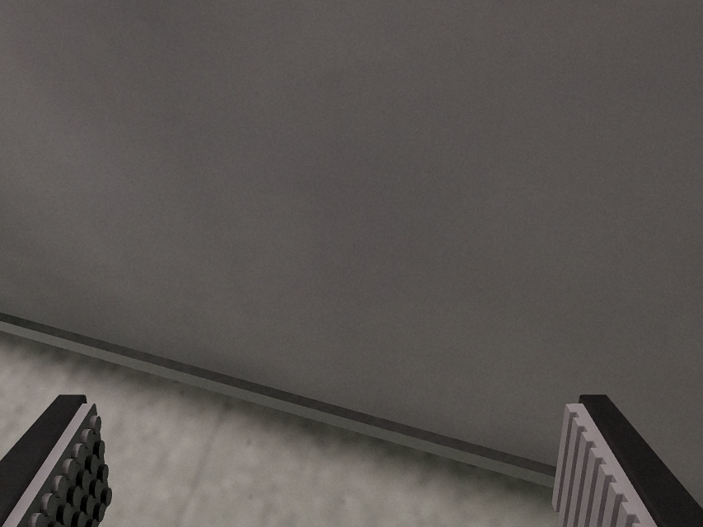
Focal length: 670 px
### i need the depth for the spot at [51, 295]
32.1 in.

### Which one is deeper in the image, the spot at [516, 370] or the spot at [188, 176]?
The spot at [516, 370].

### How far does the spot at [222, 112] lie from the point of view of this shot?
15.8 in.

### Taking the spot at [199, 220] as the reference, how far behind it is the spot at [254, 415] in depth?
14.8 in.

